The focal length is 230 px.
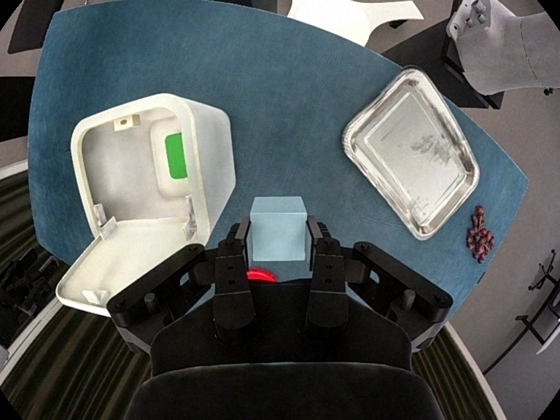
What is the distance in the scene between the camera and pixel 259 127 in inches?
12.26

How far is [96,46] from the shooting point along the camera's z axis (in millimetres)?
238

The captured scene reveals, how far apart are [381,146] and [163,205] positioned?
34.6 centimetres

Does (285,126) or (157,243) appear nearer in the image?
(157,243)

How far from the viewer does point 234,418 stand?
0.019 m

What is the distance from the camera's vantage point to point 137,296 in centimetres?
7.1

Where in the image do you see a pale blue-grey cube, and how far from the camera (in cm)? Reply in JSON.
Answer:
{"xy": [275, 234], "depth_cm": 14.7}

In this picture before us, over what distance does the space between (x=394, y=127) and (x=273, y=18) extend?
24.4cm

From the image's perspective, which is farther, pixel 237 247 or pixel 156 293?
pixel 237 247

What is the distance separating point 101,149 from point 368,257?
281 millimetres

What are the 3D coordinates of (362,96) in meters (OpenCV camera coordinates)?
(0.121, -0.167, 0.294)

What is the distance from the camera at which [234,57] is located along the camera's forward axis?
27.2cm

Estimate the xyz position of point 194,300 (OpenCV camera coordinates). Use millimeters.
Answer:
(-42, 44, 102)

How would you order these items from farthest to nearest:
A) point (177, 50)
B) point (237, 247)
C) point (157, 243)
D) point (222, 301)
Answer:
point (177, 50) > point (157, 243) > point (237, 247) > point (222, 301)

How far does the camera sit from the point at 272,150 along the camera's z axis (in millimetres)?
324

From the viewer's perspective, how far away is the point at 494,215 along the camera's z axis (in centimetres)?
37.0

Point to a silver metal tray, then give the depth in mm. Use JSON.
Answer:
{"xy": [440, 163], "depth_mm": 328}

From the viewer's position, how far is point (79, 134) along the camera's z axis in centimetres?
14.9

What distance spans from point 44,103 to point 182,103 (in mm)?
469
